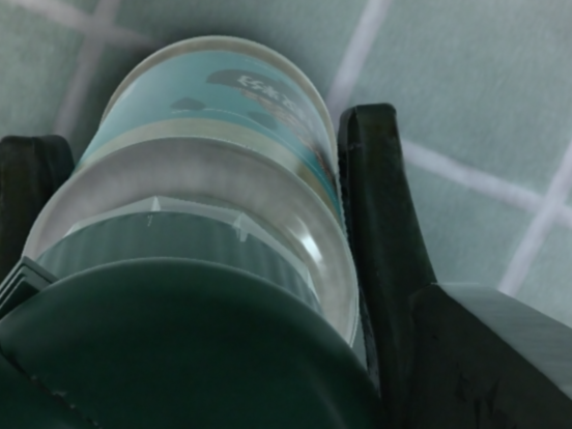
Is the spot at (420, 425) more remote from the camera than the spot at (408, 266)?
1) Yes
2) No

2

How far is the spot at (270, 79) from where the picture was taken?
1) 90 mm
2) 176 mm
3) 46 mm
4) 345 mm

2

From this vantage point, how far off is the spot at (160, 39)?
1) 284 mm
2) 198 mm

2

